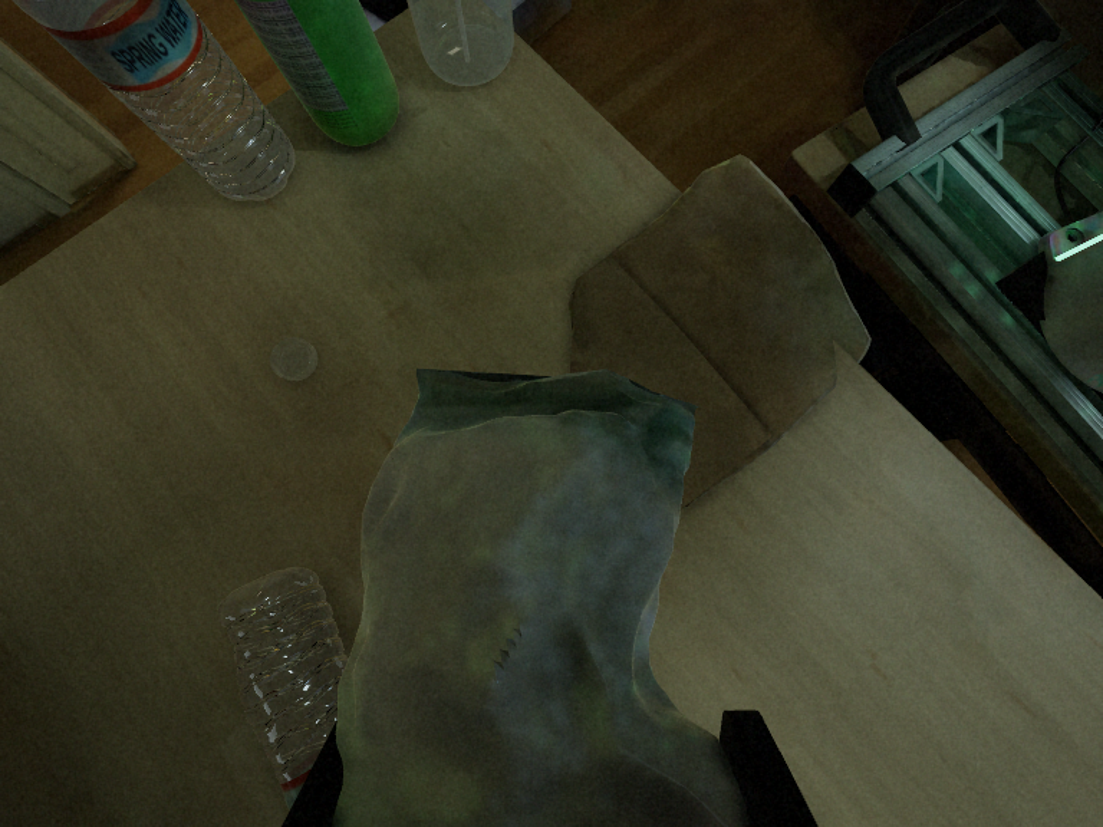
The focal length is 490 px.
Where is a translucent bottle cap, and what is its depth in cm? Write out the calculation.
Location: (290, 358)
Edge pixels: (270, 358), (317, 358)
Span in pixels = 317 - 270 = 47 px
Real span ≈ 3.3 cm
Distance = focal length * real span / span in pixels = 490 * 3.3 / 47 = 34.4 cm
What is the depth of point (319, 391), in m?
0.335
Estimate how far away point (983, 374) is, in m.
0.454
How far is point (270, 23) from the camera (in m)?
0.273
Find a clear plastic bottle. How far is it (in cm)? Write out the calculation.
Location: (197, 102)
Edge pixels: (132, 111), (208, 30)
Span in pixels = sqrt((208 - 132)^2 + (111 - 30)^2) = 111 px
Real span ≈ 6.3 cm
Distance = focal length * real span / span in pixels = 490 * 6.3 / 111 = 27.8 cm
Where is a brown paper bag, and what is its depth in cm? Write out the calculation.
Location: (695, 273)
Edge pixels: (636, 232), (793, 426)
Span in pixels = sqrt((793 - 636)^2 + (426 - 232)^2) = 250 px
Real span ≈ 17.2 cm
Distance = focal length * real span / span in pixels = 490 * 17.2 / 250 = 33.7 cm
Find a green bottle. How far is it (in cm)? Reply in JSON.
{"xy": [333, 32], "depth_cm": 28.7}
